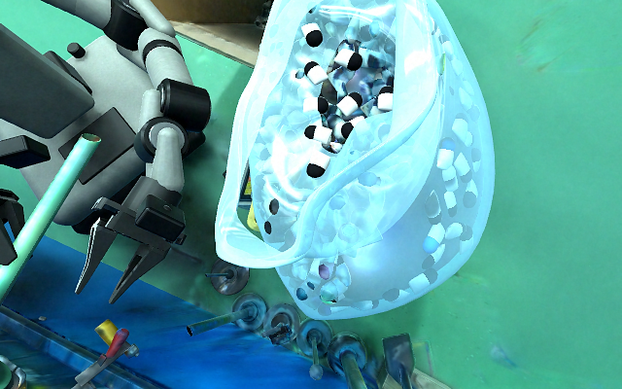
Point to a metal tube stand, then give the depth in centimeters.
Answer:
(350, 355), 76.9 centimeters

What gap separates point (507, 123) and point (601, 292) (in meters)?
0.567

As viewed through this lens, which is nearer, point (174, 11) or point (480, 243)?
point (174, 11)

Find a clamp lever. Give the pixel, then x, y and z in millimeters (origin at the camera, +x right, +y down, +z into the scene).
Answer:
(117, 338), at (-250, 186, 382)

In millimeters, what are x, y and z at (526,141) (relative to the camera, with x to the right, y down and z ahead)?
(711, -175, 980)

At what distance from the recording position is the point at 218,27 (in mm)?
917

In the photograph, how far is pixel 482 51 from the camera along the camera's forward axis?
1079 mm

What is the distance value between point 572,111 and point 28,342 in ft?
4.952

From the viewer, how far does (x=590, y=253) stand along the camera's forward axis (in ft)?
2.877

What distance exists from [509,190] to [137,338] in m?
1.073

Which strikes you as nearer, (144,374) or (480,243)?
(144,374)

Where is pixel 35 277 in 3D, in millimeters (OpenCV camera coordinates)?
(-607, 183, 653)

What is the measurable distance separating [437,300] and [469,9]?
1076 millimetres

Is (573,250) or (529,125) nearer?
(573,250)

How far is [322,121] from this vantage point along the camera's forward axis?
380 mm

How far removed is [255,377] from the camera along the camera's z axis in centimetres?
60.3

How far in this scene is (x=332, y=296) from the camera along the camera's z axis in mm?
297

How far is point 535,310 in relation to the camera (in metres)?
0.848

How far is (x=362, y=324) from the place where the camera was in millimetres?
872

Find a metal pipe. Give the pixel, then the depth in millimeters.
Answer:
(35, 229), 351 millimeters

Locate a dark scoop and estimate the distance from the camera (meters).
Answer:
(397, 350), 0.763 meters
